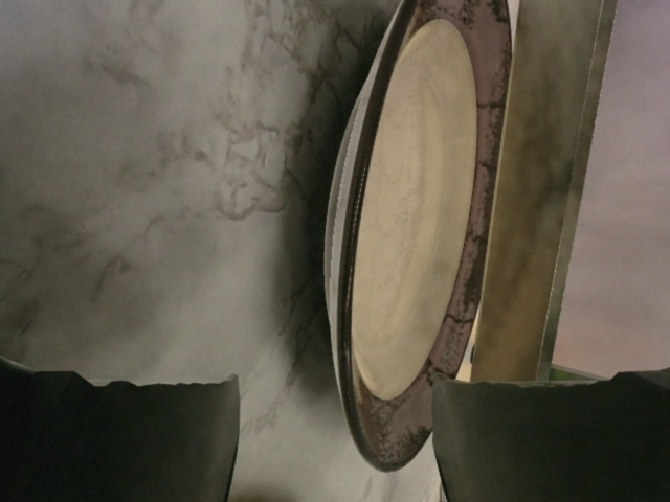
### what is distance of the spot at pixel column 539, row 105 to the camera
(a) 12 centimeters (b) 21 centimeters (c) 7 centimeters (d) 4 centimeters
(b)

### Estimate the camera's range to the spot at pixel column 375, row 454.
(a) 18 centimeters (b) 10 centimeters
(a)

### am i right that the spot at pixel column 214, row 202 is further from camera than the spot at pixel column 160, row 14
(a) No (b) Yes
(b)

### Estimate the extra distance from the camera to the spot at pixel column 398, row 95 compared with the spot at pixel column 329, row 72. [centimeters]
4 centimeters

### What distance is the spot at pixel column 434, row 414 from the camera at?
(a) 27 centimeters (b) 17 centimeters (c) 11 centimeters
(c)

